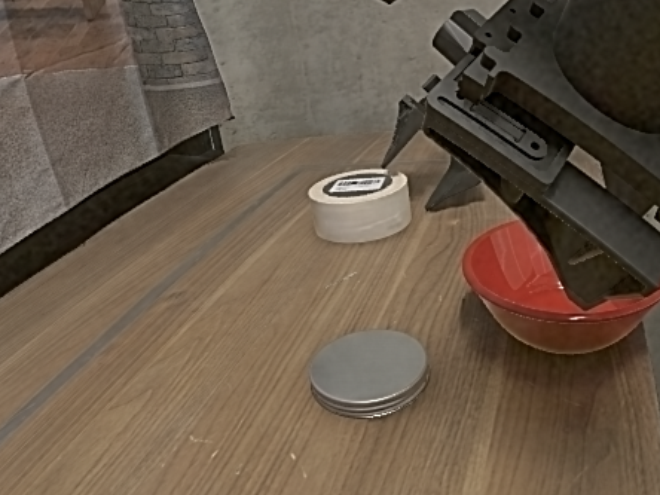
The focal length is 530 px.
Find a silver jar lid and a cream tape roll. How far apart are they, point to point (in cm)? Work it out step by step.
Silver jar lid: at (385, 361), depth ≈ 35.7 cm
Cream tape roll: at (369, 201), depth ≈ 55.9 cm
Gap across the image ≈ 12.7 cm
Depth gap = 55.9 − 35.7 = 20.2 cm
Distance = √(gap across the image² + depth gap²) = √(12.7² + 20.2²) = 23.9 cm
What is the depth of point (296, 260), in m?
0.57
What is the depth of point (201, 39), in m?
0.93
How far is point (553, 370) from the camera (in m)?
0.33
